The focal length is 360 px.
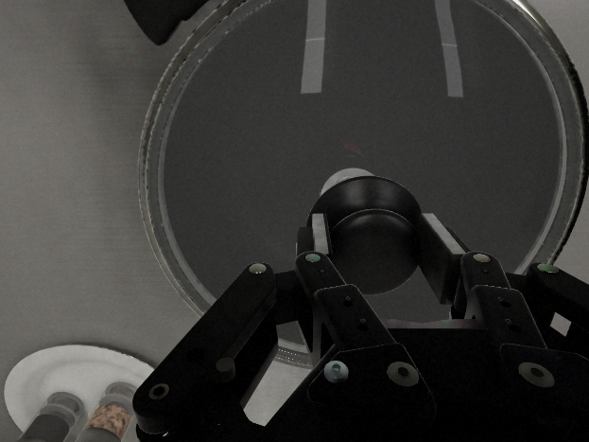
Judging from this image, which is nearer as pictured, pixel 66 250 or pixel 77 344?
pixel 66 250

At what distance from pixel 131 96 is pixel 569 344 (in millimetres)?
322

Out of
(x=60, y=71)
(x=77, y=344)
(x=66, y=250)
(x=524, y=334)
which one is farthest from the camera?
(x=77, y=344)

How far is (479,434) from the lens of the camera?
2.59 inches

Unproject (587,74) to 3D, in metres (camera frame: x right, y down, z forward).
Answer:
(0.233, -0.116, 0.282)

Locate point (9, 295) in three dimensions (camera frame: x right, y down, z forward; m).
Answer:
(-0.308, 0.081, 0.387)

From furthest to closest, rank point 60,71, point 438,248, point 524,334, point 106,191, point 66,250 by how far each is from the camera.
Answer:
point 66,250, point 106,191, point 60,71, point 438,248, point 524,334

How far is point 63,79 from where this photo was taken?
0.959 ft

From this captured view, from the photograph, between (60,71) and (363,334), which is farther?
(60,71)

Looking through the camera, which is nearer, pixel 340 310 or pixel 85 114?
pixel 340 310

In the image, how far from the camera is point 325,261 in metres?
0.116

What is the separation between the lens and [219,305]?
0.098 m

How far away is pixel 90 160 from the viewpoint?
321 mm

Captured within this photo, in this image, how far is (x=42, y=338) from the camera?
41.2cm

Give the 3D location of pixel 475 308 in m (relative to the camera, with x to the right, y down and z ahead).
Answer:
(0.048, 0.023, 0.095)

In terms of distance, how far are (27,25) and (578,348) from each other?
387 mm

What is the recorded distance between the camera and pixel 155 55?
0.283 metres

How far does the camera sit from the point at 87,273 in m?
0.372

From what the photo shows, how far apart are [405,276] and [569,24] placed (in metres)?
0.258

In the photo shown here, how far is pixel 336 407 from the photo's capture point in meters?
0.064

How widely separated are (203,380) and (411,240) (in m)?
0.106

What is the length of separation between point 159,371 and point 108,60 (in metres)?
0.289

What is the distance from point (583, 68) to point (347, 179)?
0.254m
